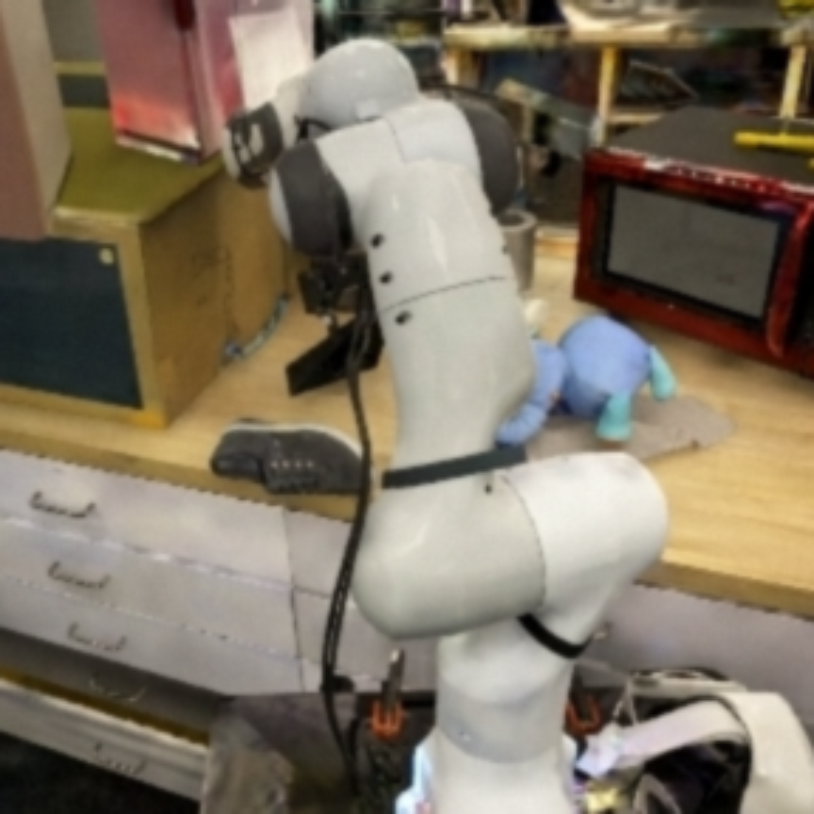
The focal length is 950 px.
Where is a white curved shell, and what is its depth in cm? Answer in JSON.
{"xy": [722, 733], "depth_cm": 89.0}
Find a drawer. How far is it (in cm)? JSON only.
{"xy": [26, 617], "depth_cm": 170.7}
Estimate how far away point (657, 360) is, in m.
1.255
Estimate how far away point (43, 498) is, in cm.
151.1
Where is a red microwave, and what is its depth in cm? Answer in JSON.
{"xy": [812, 306], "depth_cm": 130.0}
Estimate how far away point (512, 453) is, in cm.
67.0
